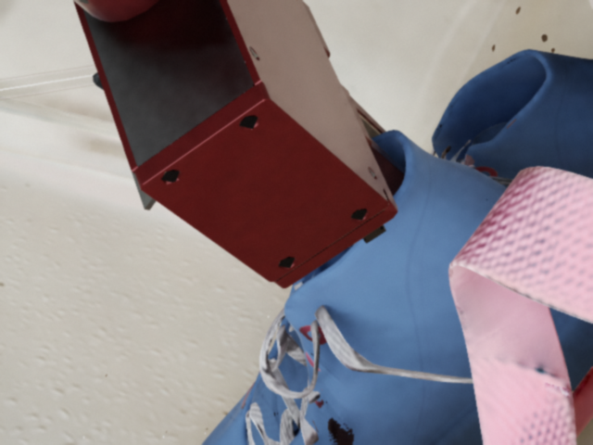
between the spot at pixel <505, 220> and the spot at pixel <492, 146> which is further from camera The spot at pixel <492, 146>.
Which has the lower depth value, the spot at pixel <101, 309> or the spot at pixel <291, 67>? The spot at pixel <291, 67>.
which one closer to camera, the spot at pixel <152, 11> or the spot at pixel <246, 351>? The spot at pixel <152, 11>.
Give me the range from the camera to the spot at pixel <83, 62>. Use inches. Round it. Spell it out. Thirty-two inches.
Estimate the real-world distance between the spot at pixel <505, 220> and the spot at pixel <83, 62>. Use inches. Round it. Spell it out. Nineteen inches.
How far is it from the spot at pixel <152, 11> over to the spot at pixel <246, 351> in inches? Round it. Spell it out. Fifteen inches.
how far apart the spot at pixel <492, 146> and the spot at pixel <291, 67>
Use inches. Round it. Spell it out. Nine inches.
